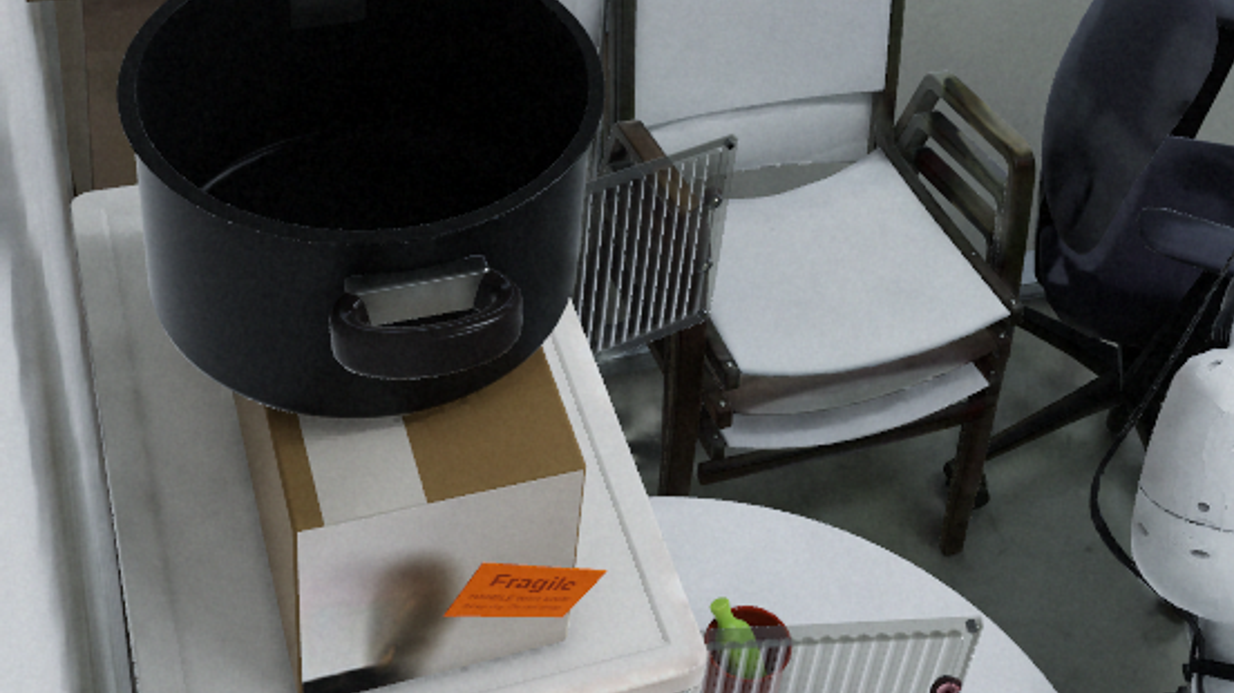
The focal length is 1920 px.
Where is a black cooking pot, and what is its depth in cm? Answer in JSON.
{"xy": [311, 244], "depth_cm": 90.2}
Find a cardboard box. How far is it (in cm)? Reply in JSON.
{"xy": [392, 539], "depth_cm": 96.6}
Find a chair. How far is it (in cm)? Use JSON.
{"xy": [864, 226], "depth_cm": 287.4}
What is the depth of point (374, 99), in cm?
113.9
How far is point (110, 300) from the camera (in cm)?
122.4
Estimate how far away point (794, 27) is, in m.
2.878
